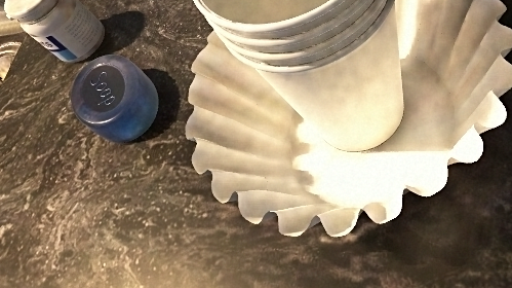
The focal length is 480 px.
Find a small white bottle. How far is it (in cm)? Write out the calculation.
Pixel: (71, 30)
Opposite edges: (47, 11), (90, 54)
Span in the image = √((90 − 47)² + (54 − 11)²) = 61 px
Physical span ≈ 5.0 cm
Distance from the camera = focal length × physical span / span in the image = 480 × 5.0 / 61 = 39.3 cm
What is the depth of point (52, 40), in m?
0.399
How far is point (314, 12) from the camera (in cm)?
17.7
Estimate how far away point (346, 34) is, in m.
0.192
